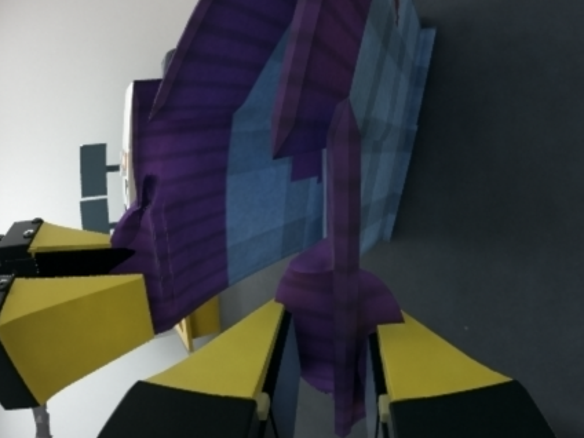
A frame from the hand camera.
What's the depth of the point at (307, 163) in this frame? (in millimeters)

Estimated at 129 millimeters.

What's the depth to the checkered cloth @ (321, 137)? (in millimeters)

That's 66 millimeters.

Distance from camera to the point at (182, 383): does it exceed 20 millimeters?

Yes.

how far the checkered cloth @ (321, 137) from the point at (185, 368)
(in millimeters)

I get 51 millimeters.

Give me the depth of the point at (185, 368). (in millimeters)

About 44 millimeters from the camera.

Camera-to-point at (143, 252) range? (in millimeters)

Approximately 87 millimeters.

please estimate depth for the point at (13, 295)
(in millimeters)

The camera is 53 millimeters from the point at (13, 295).

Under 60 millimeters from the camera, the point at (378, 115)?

No.

